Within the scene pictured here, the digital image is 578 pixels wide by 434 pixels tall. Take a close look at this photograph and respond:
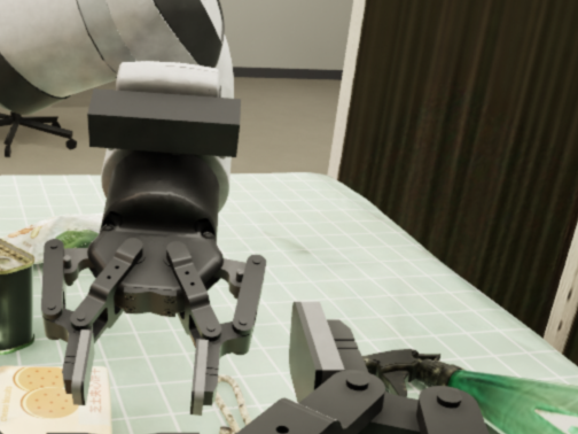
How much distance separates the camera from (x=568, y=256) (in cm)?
141.6

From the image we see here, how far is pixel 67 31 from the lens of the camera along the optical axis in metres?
0.51

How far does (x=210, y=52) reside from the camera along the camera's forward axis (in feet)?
1.80

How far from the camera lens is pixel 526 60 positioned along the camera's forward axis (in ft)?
4.62

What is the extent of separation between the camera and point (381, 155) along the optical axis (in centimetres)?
160.6

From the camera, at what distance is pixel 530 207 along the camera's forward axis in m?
1.45

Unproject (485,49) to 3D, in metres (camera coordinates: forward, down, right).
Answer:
(1.443, -0.283, 0.329)

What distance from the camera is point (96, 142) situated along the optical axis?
1.564 feet

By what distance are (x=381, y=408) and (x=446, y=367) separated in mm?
564

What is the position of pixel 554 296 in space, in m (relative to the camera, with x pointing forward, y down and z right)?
(1.450, 0.140, 0.451)

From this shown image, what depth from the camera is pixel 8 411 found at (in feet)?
1.77

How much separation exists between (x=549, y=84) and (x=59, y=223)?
878 mm

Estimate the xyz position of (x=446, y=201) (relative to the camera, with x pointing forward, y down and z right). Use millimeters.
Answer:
(1540, -27, 286)

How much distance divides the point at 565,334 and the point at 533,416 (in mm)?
862

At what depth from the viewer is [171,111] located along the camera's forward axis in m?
0.47

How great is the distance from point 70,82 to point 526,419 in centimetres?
42.2
